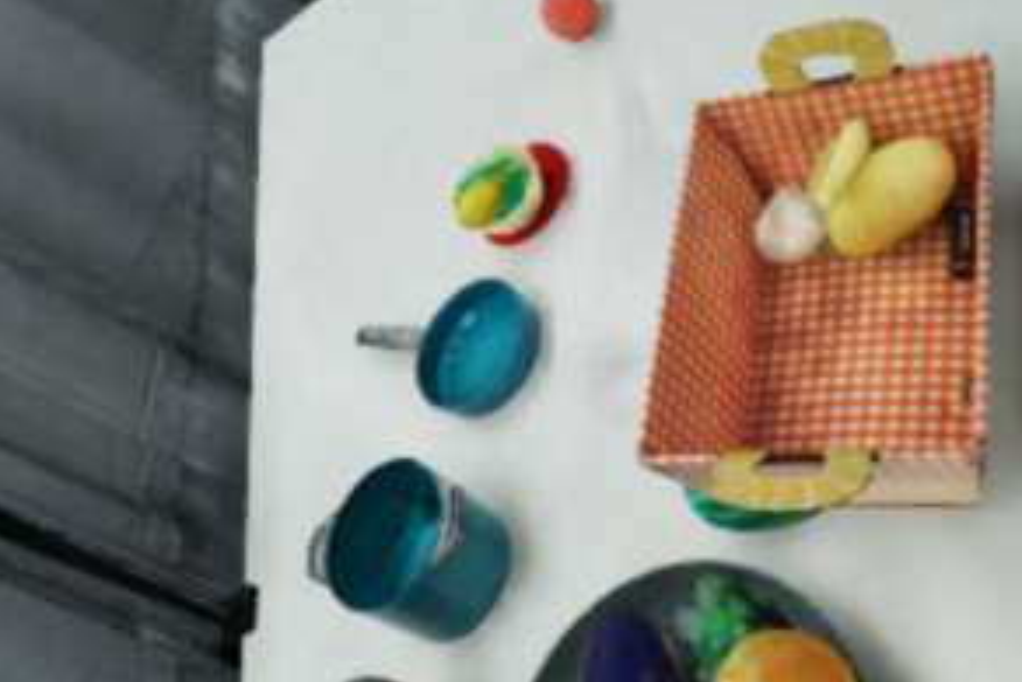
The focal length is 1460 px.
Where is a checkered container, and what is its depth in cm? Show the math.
Pixel: (722, 400)
Edges: (665, 265), (990, 270)
Span in pixels = √((990 − 665)² + (270 − 265)²) = 325 px
Real span ≈ 18.0 cm
Distance from the camera = focal length × real span ÷ span in pixels = 1460 × 18.0 ÷ 325 = 80.9 cm
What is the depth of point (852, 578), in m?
0.839
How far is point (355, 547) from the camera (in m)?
1.079
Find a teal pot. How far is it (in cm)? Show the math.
Pixel: (453, 564)
Edges: (340, 509), (496, 602)
Span in pixels = √((496 − 340)² + (602 − 509)²) = 182 px
Real span ≈ 13.4 cm
Distance from the camera = focal length × real span ÷ span in pixels = 1460 × 13.4 ÷ 182 = 107.5 cm
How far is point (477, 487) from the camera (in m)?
1.102
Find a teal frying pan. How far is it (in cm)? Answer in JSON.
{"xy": [453, 368], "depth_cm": 118.9}
